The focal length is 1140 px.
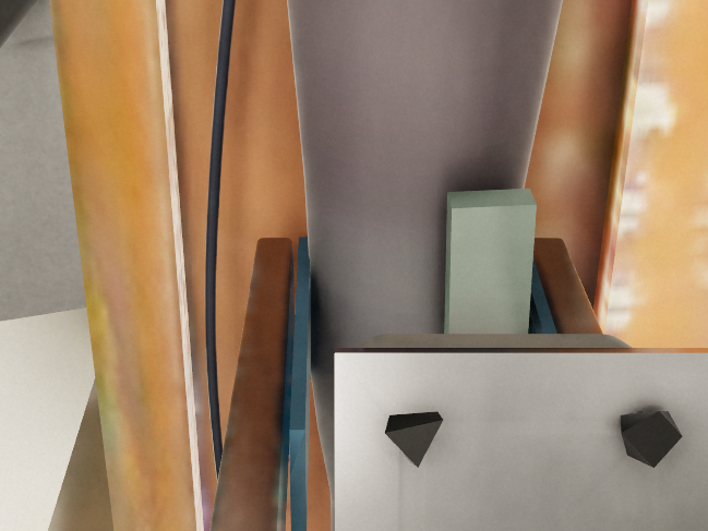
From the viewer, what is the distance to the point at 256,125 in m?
0.208

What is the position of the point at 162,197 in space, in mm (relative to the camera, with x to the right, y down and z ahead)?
(-34, -12, 204)

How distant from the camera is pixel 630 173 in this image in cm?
20.3

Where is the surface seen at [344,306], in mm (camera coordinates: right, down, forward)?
(-2, 6, 179)

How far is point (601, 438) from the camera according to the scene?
0.262 feet

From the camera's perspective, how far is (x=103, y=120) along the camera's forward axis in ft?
0.644

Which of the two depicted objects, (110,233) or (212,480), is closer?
(110,233)

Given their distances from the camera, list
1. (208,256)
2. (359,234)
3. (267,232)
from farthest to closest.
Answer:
(267,232), (208,256), (359,234)

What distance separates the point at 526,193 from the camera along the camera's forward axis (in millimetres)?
164

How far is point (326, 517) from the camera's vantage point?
0.255 metres

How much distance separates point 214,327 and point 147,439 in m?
0.040

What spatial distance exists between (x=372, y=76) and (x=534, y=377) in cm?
8.3

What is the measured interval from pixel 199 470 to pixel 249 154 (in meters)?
0.076

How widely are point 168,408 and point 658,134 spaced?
107 millimetres

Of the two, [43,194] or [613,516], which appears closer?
[613,516]

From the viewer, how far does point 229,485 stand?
5.46 inches

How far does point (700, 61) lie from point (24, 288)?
0.657 m

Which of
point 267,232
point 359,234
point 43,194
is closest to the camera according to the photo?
point 359,234

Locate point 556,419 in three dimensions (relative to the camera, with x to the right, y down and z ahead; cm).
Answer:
(1.4, 1.1, 8.0)

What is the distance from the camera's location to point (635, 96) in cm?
19.6

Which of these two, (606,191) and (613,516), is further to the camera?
(606,191)

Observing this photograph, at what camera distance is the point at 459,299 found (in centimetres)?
16.9

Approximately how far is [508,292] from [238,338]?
0.078 metres
